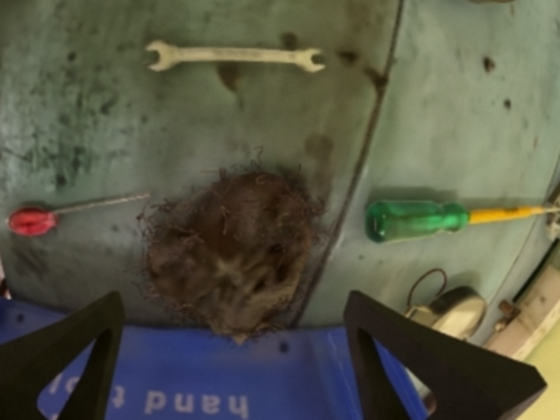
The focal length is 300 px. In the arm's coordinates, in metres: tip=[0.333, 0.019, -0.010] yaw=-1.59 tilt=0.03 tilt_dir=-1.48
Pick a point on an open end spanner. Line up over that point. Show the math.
Open end spanner: at (168, 50)
Going straight down, the gripper lands at: (231, 271)
Gap right in the image ≈ -0.031 m
Gap up in the image ≈ 0.094 m
Image right, in the arm's axes = (cos(yaw), sin(yaw)) = (cos(-1.59), sin(-1.59)) = (-0.019, -1.000)
Image up, in the arm's axes = (-sin(yaw), cos(yaw)) = (1.000, -0.019)
Move = gap right × image right + gap up × image up = -0.031 × (-0.019, -1.000) + 0.094 × (1.000, -0.019) = (0.095, 0.029) m
Target = tip + move = (0.333, 0.019) + (0.095, 0.029) = (0.428, 0.048) m
Distance to move = √(0.095² + 0.029²) = 0.099 m
Lined up before moving (within 0.02 m)? 0.099 ≥ 0.02, so no
